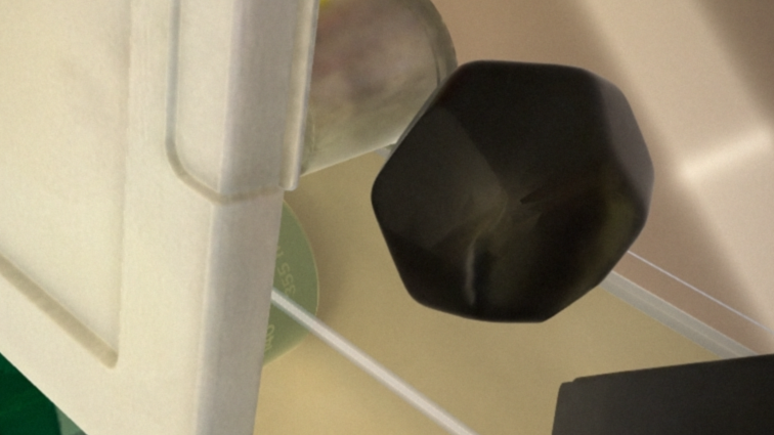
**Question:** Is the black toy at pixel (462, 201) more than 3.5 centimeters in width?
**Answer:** Yes.

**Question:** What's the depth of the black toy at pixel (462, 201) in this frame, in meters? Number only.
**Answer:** 0.249

